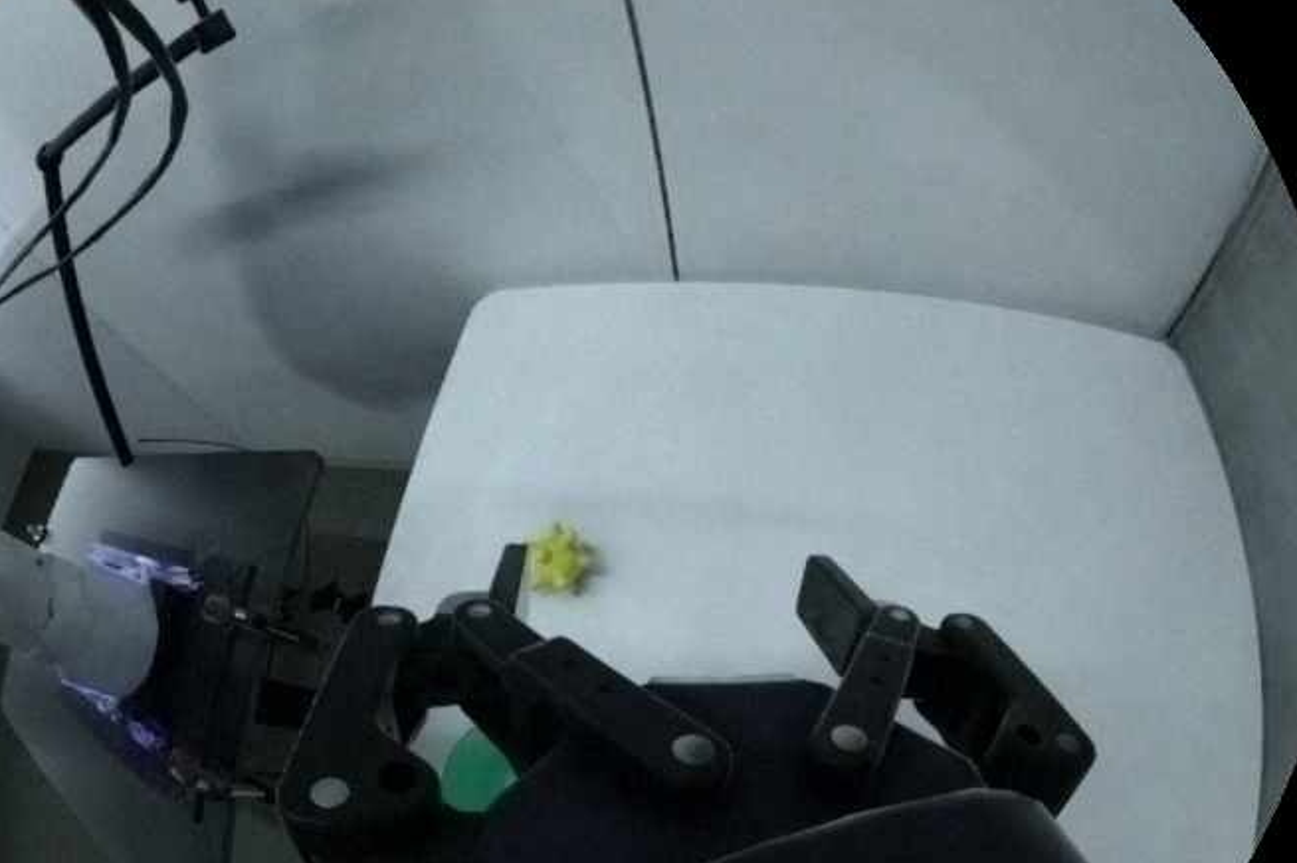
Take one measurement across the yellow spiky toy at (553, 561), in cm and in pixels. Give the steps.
True size ≈ 6.4 cm
Edges: (540, 540), (574, 592)
Size in the image = √((574 - 540)² + (592 - 540)²) = 62 px
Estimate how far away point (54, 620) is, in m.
0.318
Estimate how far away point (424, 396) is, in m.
1.119
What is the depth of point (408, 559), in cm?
59.5
